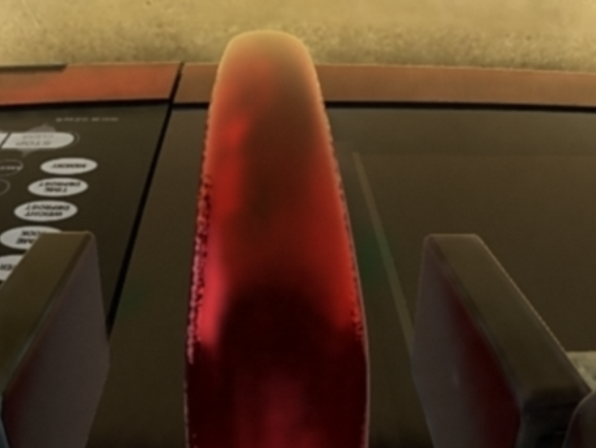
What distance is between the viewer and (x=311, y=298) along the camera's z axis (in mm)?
84

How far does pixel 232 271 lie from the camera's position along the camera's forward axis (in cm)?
8.6

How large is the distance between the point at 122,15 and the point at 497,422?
27.4cm

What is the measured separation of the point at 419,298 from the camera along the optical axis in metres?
0.084

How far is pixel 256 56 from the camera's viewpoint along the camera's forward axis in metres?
0.148

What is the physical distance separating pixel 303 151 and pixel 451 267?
0.143 feet

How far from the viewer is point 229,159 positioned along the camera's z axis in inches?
4.16

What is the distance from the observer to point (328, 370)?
77 millimetres

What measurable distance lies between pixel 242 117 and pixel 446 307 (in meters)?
0.060

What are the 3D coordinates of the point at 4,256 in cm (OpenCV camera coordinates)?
(-7.1, 0.9, 14.5)

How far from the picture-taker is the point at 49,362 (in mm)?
59

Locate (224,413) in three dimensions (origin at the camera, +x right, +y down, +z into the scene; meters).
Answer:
(-0.008, 0.022, 0.073)

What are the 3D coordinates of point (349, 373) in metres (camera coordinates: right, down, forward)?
(0.006, 0.018, 0.078)

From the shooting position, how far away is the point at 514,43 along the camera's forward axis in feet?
0.986

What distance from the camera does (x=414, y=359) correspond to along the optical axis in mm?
87
